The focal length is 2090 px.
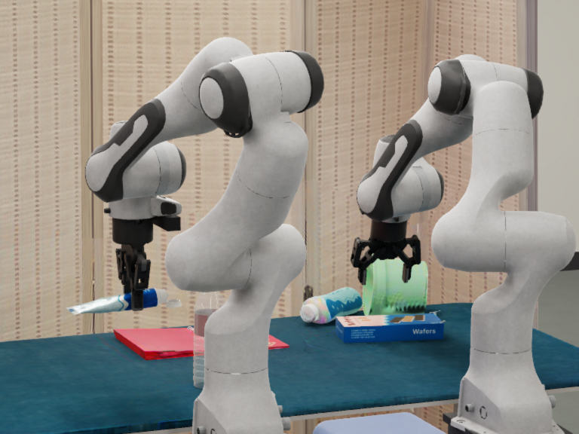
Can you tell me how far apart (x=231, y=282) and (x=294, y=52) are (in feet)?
1.344

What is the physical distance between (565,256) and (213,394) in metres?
0.673

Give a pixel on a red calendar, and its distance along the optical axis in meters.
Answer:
(163, 338), 4.374 meters

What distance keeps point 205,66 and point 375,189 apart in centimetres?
78.0

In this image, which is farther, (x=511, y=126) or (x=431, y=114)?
(x=431, y=114)

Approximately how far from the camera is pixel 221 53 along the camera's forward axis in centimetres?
345.3

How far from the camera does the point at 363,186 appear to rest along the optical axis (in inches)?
164.52

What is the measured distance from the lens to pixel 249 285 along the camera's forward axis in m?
3.567

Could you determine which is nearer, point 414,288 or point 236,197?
point 236,197

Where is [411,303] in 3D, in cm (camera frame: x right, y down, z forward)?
(26.8, 19.0, 460.5)

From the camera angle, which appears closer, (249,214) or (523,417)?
(249,214)

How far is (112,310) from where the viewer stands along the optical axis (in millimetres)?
3829

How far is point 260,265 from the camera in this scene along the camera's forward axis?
3.549 metres

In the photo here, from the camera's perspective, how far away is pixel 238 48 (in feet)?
11.373

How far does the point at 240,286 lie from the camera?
3564 mm

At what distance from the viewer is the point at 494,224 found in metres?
3.695

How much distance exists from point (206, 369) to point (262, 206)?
1.123 feet

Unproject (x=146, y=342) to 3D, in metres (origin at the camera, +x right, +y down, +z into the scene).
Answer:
(-0.296, 0.260, 4.328)

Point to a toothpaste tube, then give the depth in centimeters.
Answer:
(122,299), 383.6 centimeters
